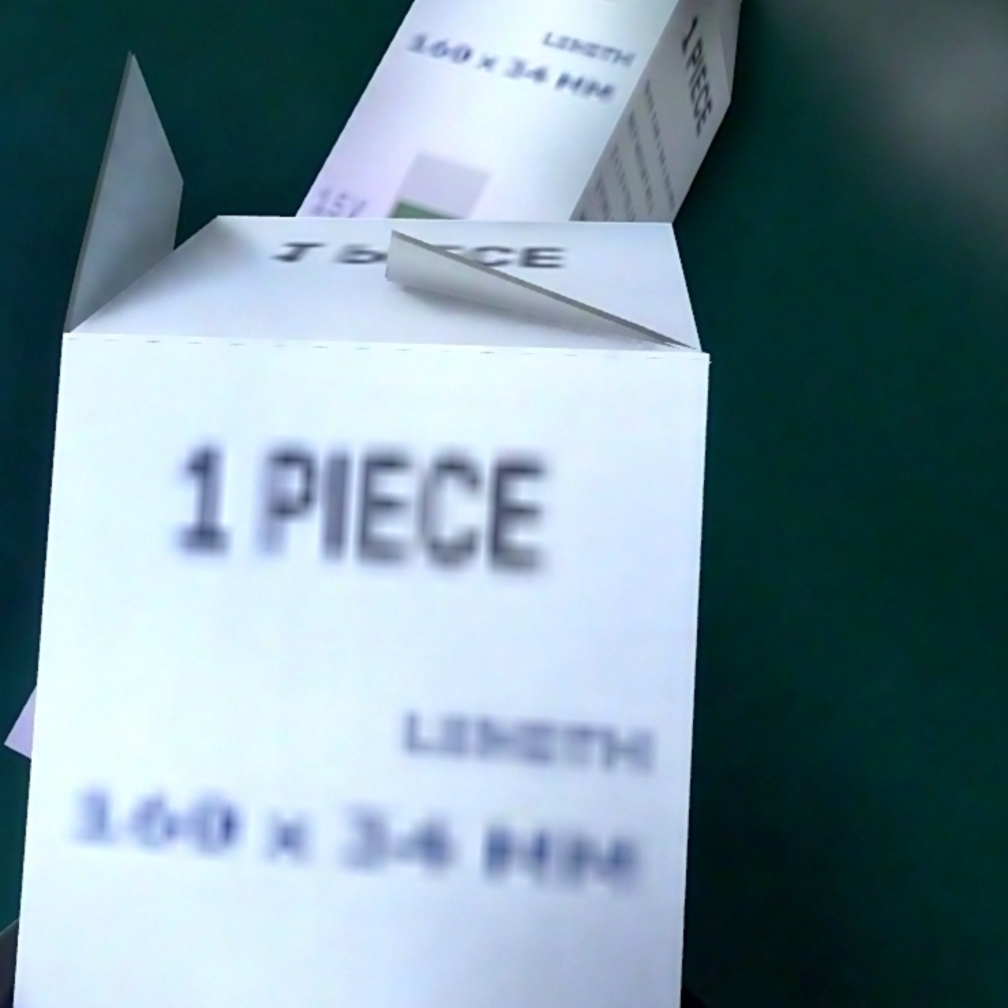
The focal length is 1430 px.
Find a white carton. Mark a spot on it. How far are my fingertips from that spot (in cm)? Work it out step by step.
Where the fingertips would meet: pixel (328, 991), depth: about 11.2 cm
White carton: pixel (422, 555), depth: about 8.9 cm
Ahead = object depth - fingertip depth = 8.9 - 11.2 = -2.3 cm
Right of the fingertips: about 0.6 cm
Down from the fingertips: about -3.5 cm
Straight-line distance = sqrt(ahead^2 + right^2 + down^2) = sqrt((-2.3)^2 + 0.6^2 + (-3.5)^2) = 4.2 cm
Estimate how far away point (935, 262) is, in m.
0.245
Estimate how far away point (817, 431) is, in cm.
23.9
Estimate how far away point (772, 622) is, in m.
0.230
